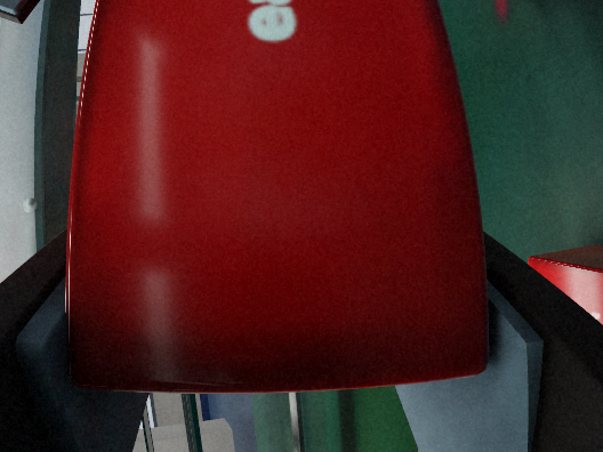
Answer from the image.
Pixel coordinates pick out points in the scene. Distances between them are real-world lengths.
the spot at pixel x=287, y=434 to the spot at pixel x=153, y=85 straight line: 81 cm
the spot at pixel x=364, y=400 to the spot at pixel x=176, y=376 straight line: 50 cm
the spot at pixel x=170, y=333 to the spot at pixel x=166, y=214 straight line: 1 cm
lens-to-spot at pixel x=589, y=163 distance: 20 cm
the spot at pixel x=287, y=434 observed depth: 75 cm
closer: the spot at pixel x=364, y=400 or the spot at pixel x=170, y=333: the spot at pixel x=170, y=333
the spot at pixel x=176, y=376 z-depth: 3 cm
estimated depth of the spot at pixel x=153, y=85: 4 cm
